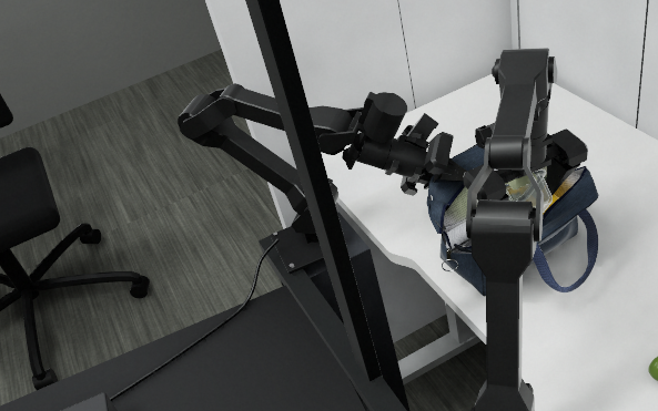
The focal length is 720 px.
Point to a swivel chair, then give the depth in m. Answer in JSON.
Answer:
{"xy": [11, 185], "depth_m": 2.326}

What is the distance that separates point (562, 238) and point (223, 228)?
1739 millimetres

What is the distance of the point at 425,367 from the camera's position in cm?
202.4

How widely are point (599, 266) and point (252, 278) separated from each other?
149.4cm

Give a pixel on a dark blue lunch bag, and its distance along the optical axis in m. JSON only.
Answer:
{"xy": [563, 213], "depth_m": 1.142}

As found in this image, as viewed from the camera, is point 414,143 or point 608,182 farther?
point 608,182

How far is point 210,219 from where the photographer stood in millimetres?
2823

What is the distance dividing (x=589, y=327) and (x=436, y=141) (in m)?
0.38

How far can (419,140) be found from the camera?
47.56 inches

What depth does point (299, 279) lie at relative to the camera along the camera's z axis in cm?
132.0

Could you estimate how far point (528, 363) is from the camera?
1.09m

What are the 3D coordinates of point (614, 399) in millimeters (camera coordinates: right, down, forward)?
(407, 277, 1011)

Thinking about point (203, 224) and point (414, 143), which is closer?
point (414, 143)

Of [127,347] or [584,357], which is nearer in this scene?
[584,357]

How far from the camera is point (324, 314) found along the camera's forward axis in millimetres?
1239

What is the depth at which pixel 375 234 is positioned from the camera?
139.9cm

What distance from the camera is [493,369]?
2.832 ft

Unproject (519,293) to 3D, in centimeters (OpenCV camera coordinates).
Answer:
(22.3, 10.2, 83.2)

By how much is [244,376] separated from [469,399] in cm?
93.5
